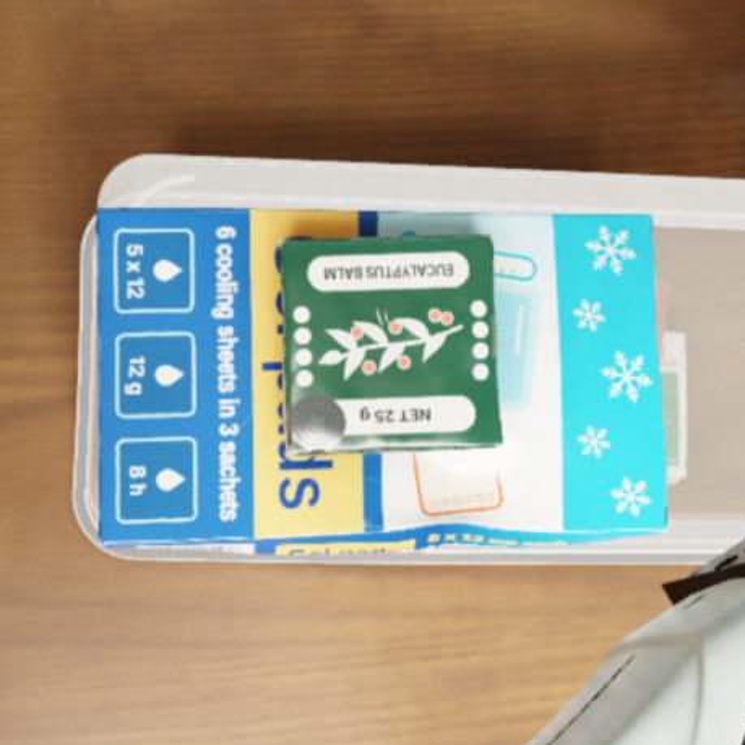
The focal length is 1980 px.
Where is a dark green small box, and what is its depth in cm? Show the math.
Position in the image: (362, 375)
Opposite edges: (384, 237), (394, 452)
Apparent size = √((394 − 384)² + (452 − 237)²) = 215 px
Physical size ≈ 6.2 cm
Distance = focal length × physical size ÷ apparent size = 1980 × 6.2 ÷ 215 = 57.1 cm
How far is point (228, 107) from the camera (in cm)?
72.5
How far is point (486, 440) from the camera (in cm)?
57.4
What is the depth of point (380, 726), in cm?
70.5
